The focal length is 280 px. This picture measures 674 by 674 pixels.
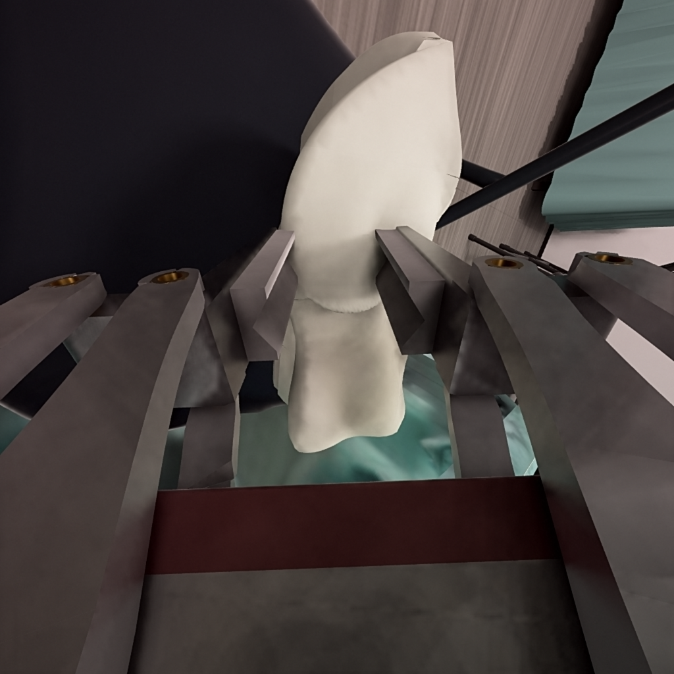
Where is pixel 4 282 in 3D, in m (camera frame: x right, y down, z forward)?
(-0.195, -0.032, 0.162)

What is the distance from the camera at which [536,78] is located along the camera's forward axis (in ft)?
3.934

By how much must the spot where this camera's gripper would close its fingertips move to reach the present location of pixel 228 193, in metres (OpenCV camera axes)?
(-0.085, -0.077, 0.102)

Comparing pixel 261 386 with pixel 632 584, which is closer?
pixel 632 584

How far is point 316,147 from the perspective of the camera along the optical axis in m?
0.099

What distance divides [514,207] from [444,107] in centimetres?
185.0

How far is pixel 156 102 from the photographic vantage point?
6.76 inches

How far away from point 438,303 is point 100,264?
0.724ft

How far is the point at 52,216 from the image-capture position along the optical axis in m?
0.162

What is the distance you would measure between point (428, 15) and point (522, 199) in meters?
1.195

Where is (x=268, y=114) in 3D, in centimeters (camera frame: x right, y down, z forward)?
(-5.3, -17.3, 21.4)

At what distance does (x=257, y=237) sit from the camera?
0.312 ft

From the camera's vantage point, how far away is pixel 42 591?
1.3 cm

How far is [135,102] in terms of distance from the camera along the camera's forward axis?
166 mm

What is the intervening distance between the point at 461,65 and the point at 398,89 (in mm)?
1158

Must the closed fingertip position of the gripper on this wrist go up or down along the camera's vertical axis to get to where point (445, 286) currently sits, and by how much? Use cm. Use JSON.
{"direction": "down", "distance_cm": 2.5}

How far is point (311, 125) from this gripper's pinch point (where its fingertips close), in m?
0.122

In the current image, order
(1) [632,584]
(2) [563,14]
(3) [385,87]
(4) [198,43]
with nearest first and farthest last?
(1) [632,584]
(3) [385,87]
(4) [198,43]
(2) [563,14]

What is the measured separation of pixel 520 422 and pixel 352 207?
3.074ft

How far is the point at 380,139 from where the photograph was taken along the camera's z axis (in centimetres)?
10.0

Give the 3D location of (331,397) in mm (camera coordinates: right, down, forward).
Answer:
(-3, 32, 143)

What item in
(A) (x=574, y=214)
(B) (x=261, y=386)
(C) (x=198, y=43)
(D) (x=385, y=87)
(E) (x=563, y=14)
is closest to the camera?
(D) (x=385, y=87)

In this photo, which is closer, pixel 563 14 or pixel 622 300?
pixel 622 300

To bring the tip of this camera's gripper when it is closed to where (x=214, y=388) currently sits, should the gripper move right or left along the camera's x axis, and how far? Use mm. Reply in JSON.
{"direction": "left", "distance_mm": 24}

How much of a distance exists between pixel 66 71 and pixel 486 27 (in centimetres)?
129.0

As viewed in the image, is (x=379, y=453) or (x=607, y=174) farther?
(x=607, y=174)

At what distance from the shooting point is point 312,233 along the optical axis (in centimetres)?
10.6
